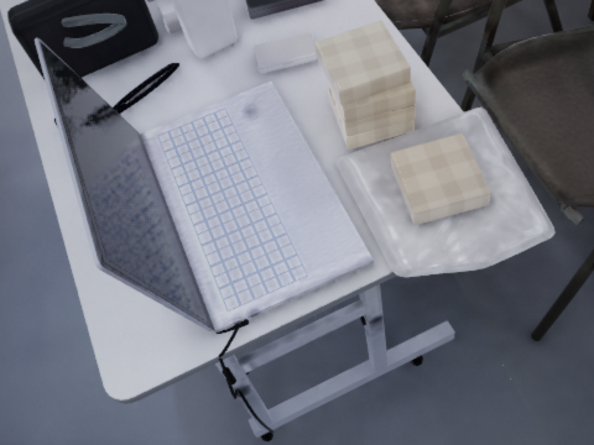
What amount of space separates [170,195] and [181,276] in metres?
0.167

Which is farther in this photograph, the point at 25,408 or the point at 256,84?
the point at 25,408

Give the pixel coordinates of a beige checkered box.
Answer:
(422, 168)

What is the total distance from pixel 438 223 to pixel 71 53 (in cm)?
64.2

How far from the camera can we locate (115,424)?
4.993ft

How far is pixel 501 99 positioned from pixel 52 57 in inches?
33.21

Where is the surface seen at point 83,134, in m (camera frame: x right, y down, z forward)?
(-0.248, -0.103, 0.798)

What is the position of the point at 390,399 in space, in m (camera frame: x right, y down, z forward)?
(0.201, 0.382, 1.458)

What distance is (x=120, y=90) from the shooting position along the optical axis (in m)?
1.108

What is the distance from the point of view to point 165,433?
149.4 centimetres

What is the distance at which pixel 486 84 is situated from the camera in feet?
4.395

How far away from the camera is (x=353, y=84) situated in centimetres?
87.4

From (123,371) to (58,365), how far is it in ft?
2.860

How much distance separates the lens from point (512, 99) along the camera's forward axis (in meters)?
1.314

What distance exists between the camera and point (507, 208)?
0.858 meters

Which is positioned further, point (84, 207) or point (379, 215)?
point (379, 215)

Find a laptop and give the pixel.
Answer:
(280, 226)

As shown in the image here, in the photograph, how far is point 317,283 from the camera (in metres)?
0.849

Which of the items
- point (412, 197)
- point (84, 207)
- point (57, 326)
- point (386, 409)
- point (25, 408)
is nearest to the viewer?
point (84, 207)
